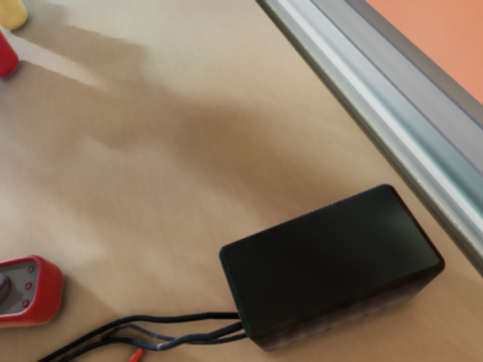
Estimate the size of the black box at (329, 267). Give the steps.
Real size ≈ 14.0 cm
Edge pixels: (235, 304), (424, 231)
Size in pixels = sqrt((424 - 235)^2 + (304 - 231)^2) = 203 px
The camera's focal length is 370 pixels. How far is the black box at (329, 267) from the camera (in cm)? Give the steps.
Depth = focal length * real size / size in pixels = 370 * 14.0 / 203 = 25.5 cm
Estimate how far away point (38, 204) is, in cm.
48.7
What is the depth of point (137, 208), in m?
0.446
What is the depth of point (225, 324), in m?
0.357
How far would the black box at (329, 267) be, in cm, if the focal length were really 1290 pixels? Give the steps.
Depth = focal length * real size / size in pixels = 1290 * 14.0 / 203 = 89.0 cm
